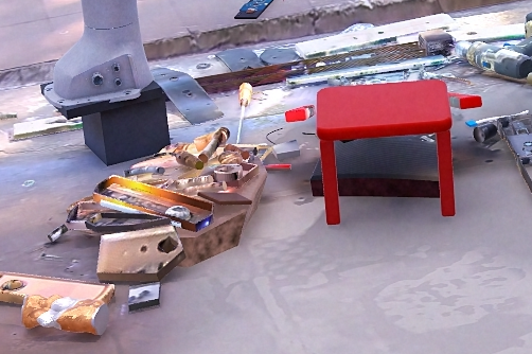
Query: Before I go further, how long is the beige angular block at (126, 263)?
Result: 0.5 feet
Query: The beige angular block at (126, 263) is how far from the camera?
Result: 11.1 feet
